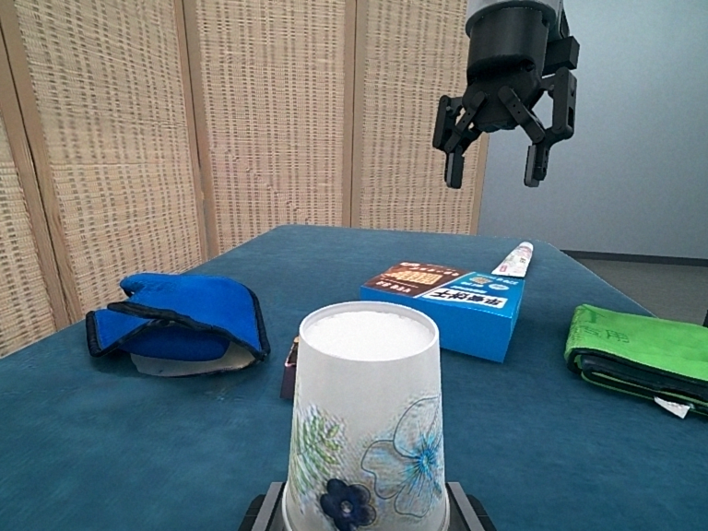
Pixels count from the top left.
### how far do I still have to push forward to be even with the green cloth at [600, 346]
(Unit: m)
0.161

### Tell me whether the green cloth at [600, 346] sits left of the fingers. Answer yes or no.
No

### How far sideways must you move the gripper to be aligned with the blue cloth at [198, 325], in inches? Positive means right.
-4.9

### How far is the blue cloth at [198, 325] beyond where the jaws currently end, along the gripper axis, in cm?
10.7

